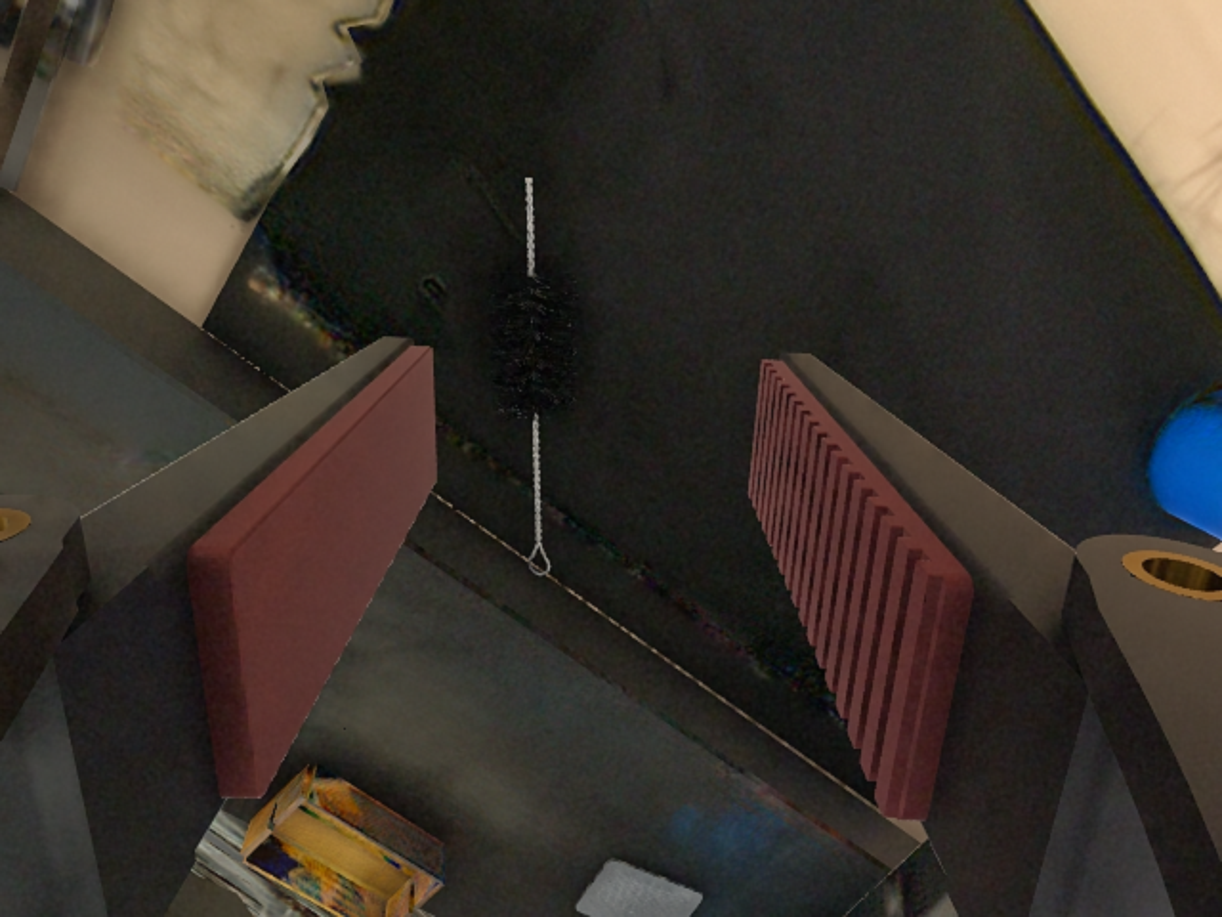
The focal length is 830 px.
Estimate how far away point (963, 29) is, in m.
0.239
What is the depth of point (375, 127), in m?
0.223
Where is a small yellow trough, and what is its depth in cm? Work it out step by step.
Pixel: (310, 839)
Edge pixels: (267, 804), (423, 903)
Apparent size = √((423 − 267)² + (903 − 804)²) = 185 px
True size ≈ 5.4 cm
Depth = focal length × true size ÷ apparent size = 830 × 5.4 ÷ 185 = 24.2 cm
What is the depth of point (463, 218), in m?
0.235
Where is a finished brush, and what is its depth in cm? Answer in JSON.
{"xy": [527, 337], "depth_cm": 24.1}
